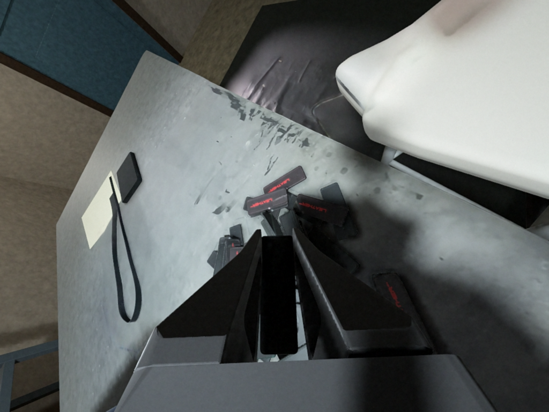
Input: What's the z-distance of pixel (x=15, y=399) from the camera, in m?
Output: It's 0.87 metres away.
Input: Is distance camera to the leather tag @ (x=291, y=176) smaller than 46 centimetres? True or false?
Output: True.
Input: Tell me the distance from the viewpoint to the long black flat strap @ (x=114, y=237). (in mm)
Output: It's 485 millimetres away.
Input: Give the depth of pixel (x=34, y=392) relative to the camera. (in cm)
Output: The depth is 91 centimetres.
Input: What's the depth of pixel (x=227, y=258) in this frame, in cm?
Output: Around 25 centimetres.
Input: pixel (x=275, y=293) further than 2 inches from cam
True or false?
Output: True.
